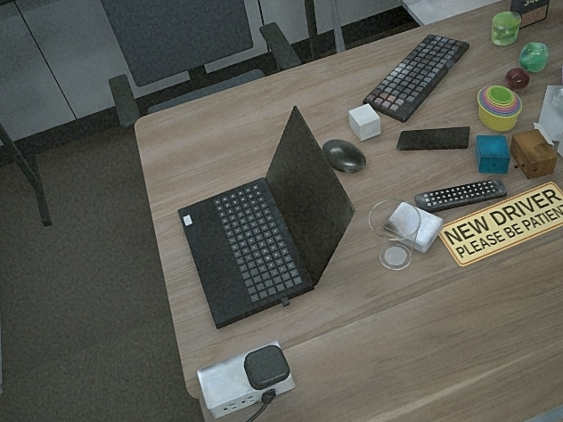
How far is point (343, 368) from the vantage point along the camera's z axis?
1.073 metres

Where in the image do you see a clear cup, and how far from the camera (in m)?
[395, 224], 1.233 m

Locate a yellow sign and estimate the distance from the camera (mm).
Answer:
[463, 233], 1260 mm

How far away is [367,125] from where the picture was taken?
1427mm

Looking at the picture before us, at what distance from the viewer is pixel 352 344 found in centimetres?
109.7

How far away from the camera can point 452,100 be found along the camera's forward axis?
1.495m

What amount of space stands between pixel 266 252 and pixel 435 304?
13.60 inches

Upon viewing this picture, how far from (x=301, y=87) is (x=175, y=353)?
1.018 m

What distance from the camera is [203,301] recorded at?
125.7 cm

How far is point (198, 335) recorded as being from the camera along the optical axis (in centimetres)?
121.2

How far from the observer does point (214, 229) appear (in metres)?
1.338

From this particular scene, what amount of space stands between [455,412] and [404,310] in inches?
7.61

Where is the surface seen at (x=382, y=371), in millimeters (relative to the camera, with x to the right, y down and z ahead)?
(165, 263, 1059)

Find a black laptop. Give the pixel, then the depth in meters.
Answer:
[253, 252], 1.286 meters

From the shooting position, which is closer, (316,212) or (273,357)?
(273,357)

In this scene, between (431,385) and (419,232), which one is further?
(419,232)

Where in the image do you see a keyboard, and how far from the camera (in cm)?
(409, 88), 151.5 cm

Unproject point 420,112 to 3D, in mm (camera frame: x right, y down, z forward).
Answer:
(320, -226, 1485)

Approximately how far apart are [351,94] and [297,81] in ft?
0.489

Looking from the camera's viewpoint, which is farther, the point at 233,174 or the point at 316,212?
the point at 233,174

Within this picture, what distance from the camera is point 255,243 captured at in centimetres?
129.9

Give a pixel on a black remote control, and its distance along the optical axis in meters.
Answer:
(462, 196), 1.299 meters
